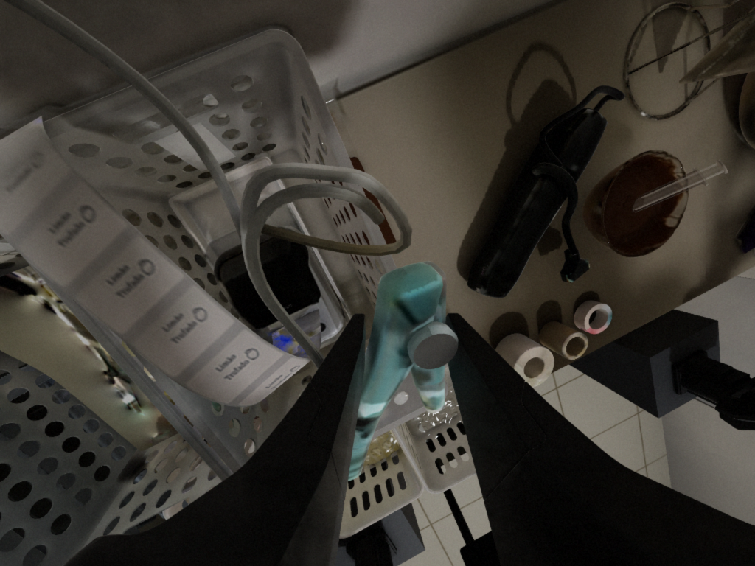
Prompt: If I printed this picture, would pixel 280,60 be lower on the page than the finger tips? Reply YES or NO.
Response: NO

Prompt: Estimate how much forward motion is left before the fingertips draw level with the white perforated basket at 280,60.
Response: around 5.7 in

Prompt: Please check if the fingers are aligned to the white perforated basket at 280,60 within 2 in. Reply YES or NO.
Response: NO

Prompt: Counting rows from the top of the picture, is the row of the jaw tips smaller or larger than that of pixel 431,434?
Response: smaller

